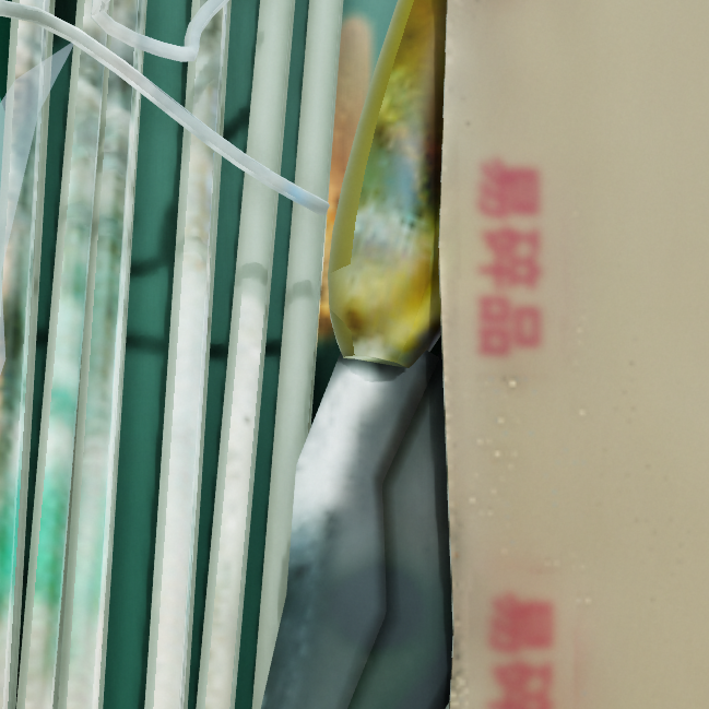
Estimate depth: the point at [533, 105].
approximately 46.8 centimeters
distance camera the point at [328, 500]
approximately 46.1 centimeters
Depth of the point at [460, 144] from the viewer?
approximately 46.6 centimeters
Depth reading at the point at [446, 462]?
approximately 46.3 centimeters
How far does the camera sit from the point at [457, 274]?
approximately 46.1 centimeters
